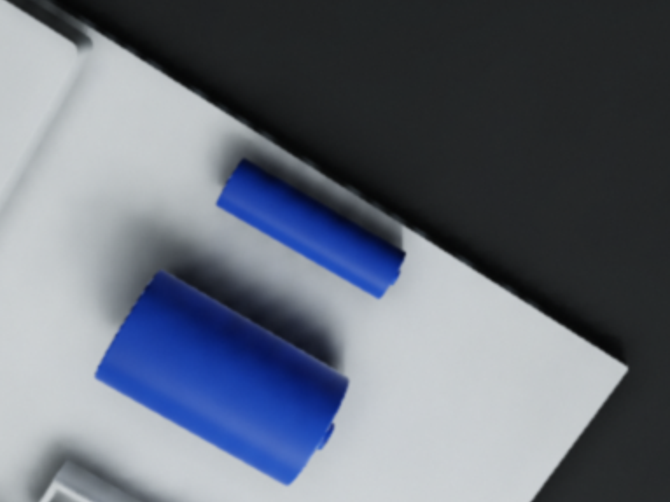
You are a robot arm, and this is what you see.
The distance between the lens and the spot at pixel (422, 301) is 0.351 meters.
The image puts the large blue cylinder seen at (275, 418) at a depth of 0.329 meters.
From where the picture was taken, the thin blue rod seen at (359, 254) is about 0.335 meters away.
The thin blue rod seen at (359, 254) lies at a distance from the large blue cylinder seen at (275, 418) of about 0.047 meters.
Measured in 3D, the distance from the spot at pixel (424, 32) to the spot at pixel (642, 202) is 0.074 meters.
The spot at pixel (403, 151) and the spot at pixel (390, 81) sit about 0.019 meters from each other.
Straight-line distance, the spot at pixel (422, 301) to the spot at pixel (602, 125): 0.068 meters.
